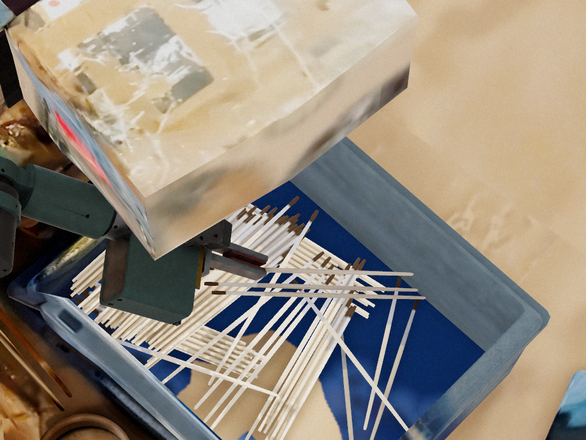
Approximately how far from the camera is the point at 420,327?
2237mm

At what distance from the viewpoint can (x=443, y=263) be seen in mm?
2175

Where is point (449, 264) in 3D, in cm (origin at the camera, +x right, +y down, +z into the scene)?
(14.6, 4.1, 216.7)

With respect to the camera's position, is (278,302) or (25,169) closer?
(25,169)

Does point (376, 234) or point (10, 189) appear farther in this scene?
point (376, 234)

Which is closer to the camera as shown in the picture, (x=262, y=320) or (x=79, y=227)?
(x=79, y=227)

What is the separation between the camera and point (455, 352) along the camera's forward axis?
2.228 metres

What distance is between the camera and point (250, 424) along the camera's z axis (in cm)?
220.3

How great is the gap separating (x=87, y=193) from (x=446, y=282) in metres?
0.364

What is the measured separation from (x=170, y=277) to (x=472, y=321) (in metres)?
0.310

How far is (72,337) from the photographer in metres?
2.206

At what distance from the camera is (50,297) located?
2.136 m

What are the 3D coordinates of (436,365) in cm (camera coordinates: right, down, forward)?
(13.8, 13.9, 222.4)

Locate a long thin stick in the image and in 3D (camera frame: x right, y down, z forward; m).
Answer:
(298, 271), at (0.005, 0.048, 2.174)

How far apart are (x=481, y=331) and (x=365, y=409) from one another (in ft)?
0.437

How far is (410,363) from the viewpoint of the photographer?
2.224m

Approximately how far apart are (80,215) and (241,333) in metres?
0.236

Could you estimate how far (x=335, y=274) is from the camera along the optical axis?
2166mm
